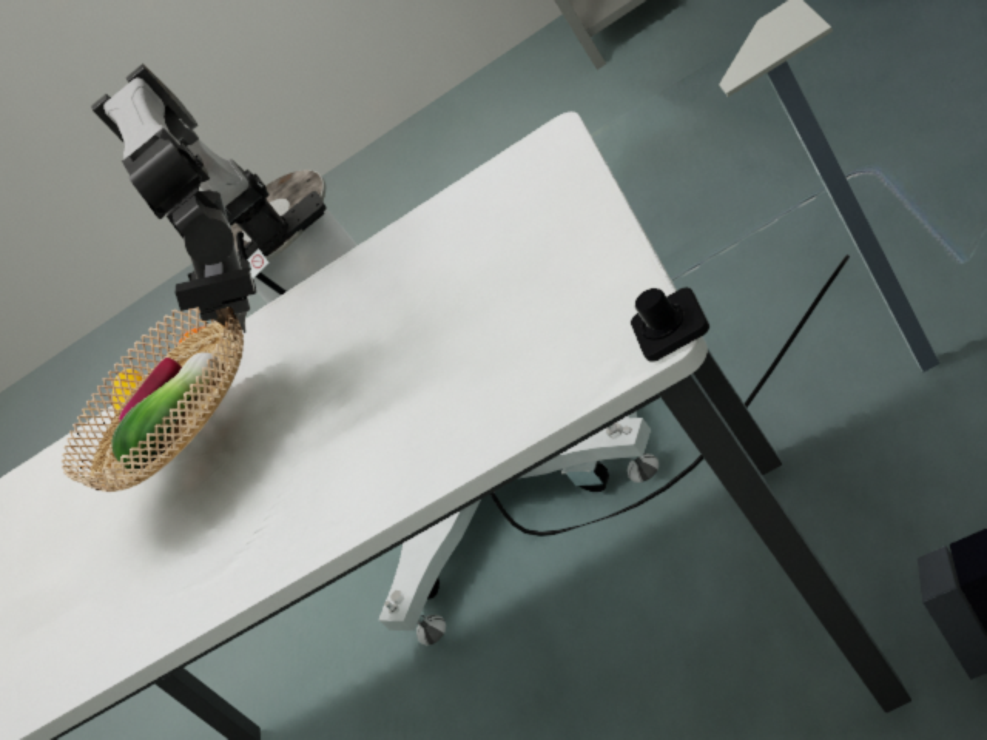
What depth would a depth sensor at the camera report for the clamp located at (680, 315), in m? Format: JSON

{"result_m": 1.3}

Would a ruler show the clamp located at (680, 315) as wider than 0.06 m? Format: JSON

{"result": true}

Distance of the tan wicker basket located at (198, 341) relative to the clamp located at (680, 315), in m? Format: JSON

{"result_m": 0.7}

